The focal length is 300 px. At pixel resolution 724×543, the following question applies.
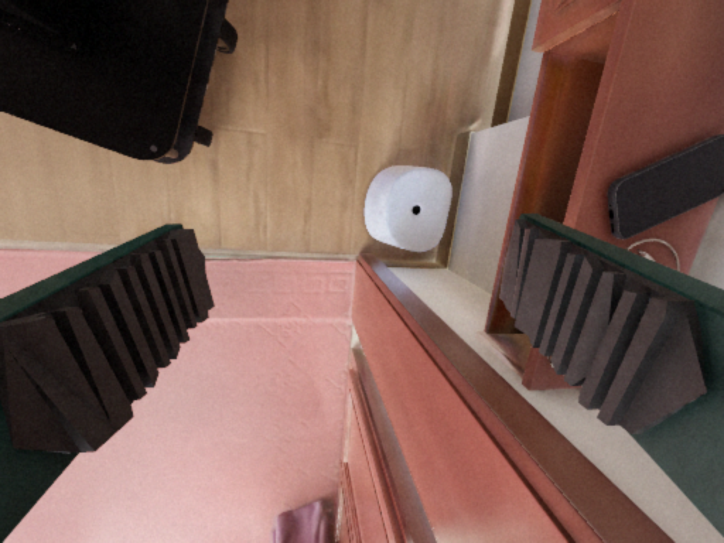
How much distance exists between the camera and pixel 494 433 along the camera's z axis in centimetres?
34.9

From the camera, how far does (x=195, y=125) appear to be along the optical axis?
0.70 metres

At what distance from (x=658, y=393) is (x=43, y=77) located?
880 mm

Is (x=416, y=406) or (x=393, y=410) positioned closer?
(x=416, y=406)

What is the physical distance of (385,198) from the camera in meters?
0.90

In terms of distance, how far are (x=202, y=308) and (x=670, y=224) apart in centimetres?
57.8

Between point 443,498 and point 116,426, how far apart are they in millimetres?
529

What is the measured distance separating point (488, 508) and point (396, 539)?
38.9cm

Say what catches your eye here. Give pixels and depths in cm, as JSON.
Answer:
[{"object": "cupboard", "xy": [365, 468], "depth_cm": 90.9}, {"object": "black phone", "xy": [685, 183], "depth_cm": 37.8}, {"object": "small white round stool", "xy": [393, 214], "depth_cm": 90.6}]

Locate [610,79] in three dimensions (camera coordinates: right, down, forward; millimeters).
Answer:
(283, -219, 339)

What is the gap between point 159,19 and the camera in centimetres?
55.1

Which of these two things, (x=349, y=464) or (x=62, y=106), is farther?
(x=349, y=464)

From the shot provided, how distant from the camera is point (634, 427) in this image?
0.04 meters

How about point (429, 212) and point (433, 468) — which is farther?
point (429, 212)

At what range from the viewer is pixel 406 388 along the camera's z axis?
600mm

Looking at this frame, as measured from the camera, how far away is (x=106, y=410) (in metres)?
0.05

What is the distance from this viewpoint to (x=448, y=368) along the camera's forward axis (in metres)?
0.46

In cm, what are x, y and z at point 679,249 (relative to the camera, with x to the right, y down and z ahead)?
(45.5, -3.1, 42.5)
